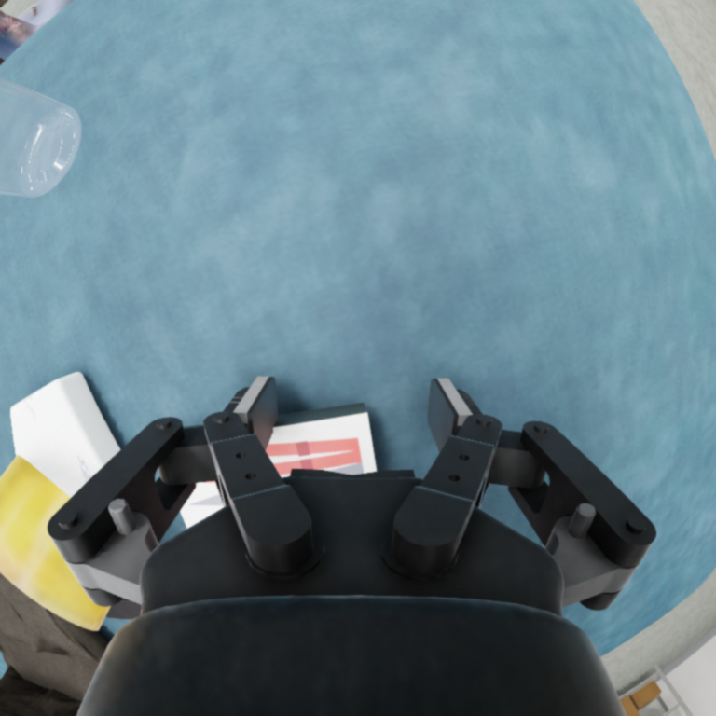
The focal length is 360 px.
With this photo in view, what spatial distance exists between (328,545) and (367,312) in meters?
0.108

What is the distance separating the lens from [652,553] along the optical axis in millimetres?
197

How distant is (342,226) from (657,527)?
0.307 m

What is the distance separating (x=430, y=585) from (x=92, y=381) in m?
0.187

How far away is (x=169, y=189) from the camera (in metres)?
0.141

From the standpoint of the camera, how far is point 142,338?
154 mm

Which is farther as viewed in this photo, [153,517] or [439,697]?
[153,517]

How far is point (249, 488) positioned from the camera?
2.72 inches

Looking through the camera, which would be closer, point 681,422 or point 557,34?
point 557,34

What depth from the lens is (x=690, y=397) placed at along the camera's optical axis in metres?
0.170

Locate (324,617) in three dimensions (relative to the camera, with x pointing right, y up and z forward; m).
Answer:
(-0.003, -0.021, 0.024)

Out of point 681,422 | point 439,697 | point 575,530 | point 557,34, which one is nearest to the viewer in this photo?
point 439,697

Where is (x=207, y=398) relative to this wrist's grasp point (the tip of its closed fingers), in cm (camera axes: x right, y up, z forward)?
(-6.9, -0.2, 0.7)

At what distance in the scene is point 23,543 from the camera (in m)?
0.092

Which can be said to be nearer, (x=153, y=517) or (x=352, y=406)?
(x=153, y=517)

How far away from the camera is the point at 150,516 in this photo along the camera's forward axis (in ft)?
0.264

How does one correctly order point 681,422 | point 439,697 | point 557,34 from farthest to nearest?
1. point 681,422
2. point 557,34
3. point 439,697

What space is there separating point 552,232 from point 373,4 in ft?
0.499

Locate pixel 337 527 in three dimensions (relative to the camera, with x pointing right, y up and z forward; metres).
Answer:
(-0.004, -0.034, 0.068)

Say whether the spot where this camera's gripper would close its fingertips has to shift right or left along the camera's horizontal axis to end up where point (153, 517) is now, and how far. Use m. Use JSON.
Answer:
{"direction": "left", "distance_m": 0.054}

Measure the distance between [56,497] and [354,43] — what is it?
9.98 inches

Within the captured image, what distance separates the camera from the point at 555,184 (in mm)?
145

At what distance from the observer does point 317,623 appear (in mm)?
23

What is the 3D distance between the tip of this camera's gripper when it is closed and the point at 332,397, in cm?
1.2

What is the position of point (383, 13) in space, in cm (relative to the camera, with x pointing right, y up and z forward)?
(1.3, 17.6, 12.5)

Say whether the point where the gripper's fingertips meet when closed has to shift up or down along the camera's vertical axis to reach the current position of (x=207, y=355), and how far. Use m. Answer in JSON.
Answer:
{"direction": "up", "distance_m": 0.018}

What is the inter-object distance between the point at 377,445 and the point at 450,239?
0.100m
